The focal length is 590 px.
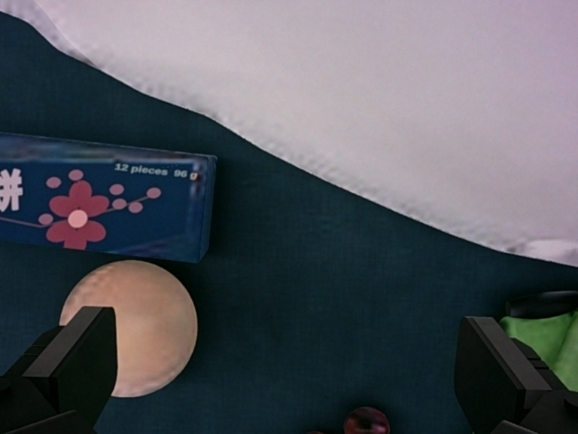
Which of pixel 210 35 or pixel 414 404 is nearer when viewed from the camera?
pixel 210 35

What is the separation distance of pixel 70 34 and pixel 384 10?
0.508 feet

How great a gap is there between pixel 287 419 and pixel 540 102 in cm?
21.0

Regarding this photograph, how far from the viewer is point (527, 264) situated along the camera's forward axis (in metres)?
0.31

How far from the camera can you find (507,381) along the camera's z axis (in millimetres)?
115

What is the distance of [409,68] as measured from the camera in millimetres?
293

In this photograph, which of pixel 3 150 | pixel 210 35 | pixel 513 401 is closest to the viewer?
pixel 513 401

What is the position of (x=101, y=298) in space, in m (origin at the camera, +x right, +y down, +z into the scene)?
(-0.082, 0.036, 0.259)

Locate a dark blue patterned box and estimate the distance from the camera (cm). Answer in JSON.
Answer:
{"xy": [122, 206], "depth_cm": 26.7}

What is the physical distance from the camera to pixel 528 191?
0.30 m

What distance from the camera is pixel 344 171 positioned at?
0.30 meters

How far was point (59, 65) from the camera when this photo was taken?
294mm

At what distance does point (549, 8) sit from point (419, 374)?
0.644 feet

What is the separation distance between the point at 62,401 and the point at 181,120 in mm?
204

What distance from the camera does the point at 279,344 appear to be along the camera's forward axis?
31.1 centimetres

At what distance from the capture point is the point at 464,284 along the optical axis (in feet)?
1.01

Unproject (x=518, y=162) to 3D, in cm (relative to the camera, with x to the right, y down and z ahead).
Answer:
(11.6, -2.8, 29.8)

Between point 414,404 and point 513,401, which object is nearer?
point 513,401
